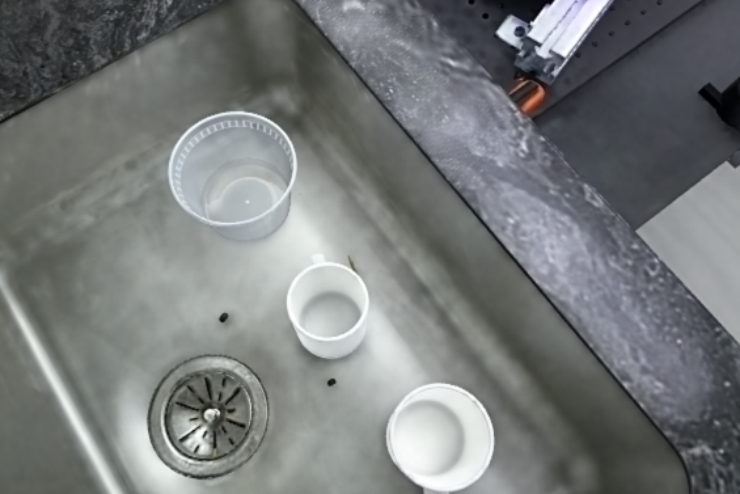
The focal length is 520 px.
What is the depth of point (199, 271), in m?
0.53
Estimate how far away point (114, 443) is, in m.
0.48
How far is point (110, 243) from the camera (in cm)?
53.7
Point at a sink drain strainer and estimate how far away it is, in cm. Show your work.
Position in the image: (199, 423)
Opposite edges: (176, 447), (240, 384)
Apparent size = √((240 − 176)² + (447 − 384)²) = 90 px
Physical size ≈ 8.1 cm
Distance = focal length × physical size / apparent size = 520 × 8.1 / 90 = 46.8 cm
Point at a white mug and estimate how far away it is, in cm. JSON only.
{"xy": [422, 425], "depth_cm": 47.9}
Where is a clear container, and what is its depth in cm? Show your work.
Position in the image: (215, 144)
Opposite edges: (182, 136), (289, 206)
Apparent size = √((289 − 182)² + (206 − 136)²) = 128 px
Physical size ≈ 11.8 cm
Distance = focal length × physical size / apparent size = 520 × 11.8 / 128 = 47.9 cm
